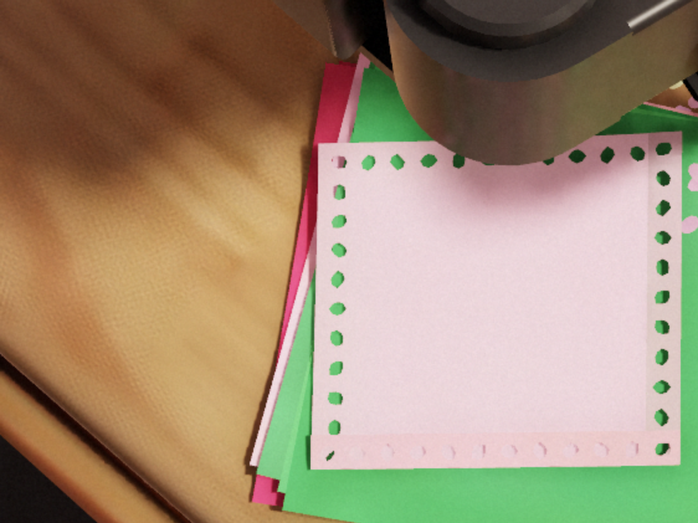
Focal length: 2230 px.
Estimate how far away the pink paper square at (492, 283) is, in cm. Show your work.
True size ≈ 10.9 cm
Opposite edges: (315, 283), (647, 283)
Size in pixels = 647 - 315 = 332 px
Depth = focal length · true size / size in pixels = 2230 · 10.9 / 332 = 73.2 cm
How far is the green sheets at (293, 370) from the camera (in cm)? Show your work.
True size ≈ 6.9 cm
Opposite edges: (272, 478), (313, 273)
Size in pixels = √((313 - 272)² + (478 - 273)²) = 209 px
Depth = focal length · true size / size in pixels = 2230 · 6.9 / 209 = 73.6 cm
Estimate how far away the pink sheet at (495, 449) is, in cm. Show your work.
True size ≈ 1.1 cm
Opposite edges: (495, 432), (495, 466)
Size in pixels = 466 - 432 = 34 px
Depth = focal length · true size / size in pixels = 2230 · 1.1 / 34 = 72.1 cm
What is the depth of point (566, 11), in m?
0.469
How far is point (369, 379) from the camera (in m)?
0.724
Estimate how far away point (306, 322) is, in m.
0.733
